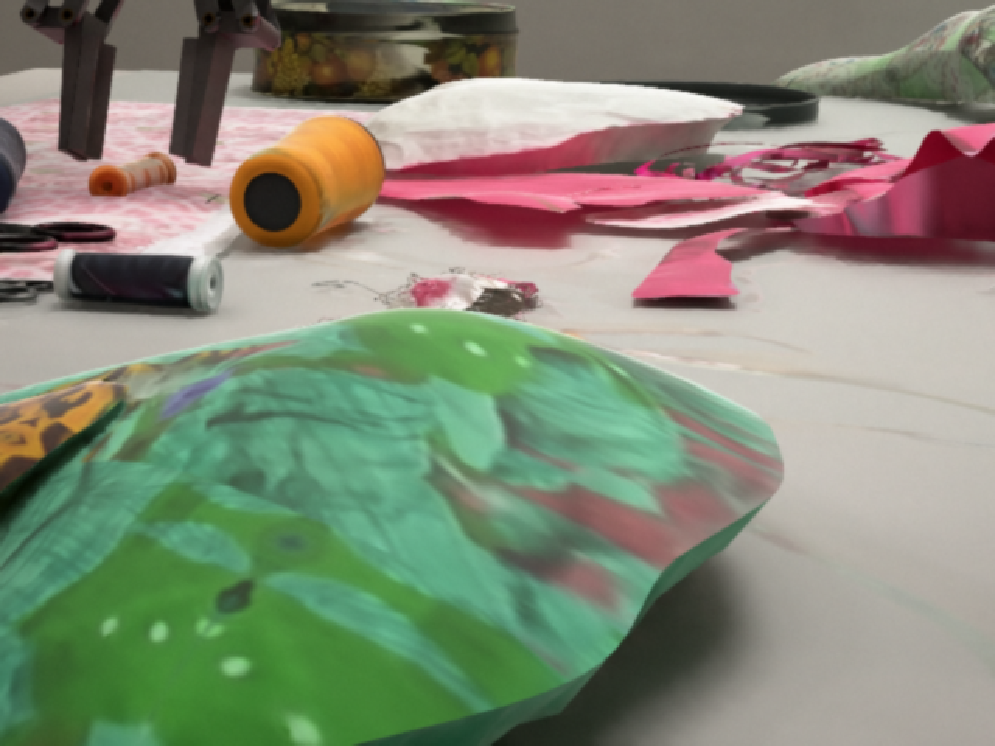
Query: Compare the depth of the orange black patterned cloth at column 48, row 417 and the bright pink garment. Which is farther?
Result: bright pink garment
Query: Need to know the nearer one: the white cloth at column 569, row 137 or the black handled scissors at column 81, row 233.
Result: black handled scissors
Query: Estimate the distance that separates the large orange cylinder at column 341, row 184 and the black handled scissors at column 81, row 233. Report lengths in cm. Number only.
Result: 11.7
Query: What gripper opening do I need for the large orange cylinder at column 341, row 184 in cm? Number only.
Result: 4.4
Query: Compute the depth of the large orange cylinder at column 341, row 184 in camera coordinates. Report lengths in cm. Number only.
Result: 95.5
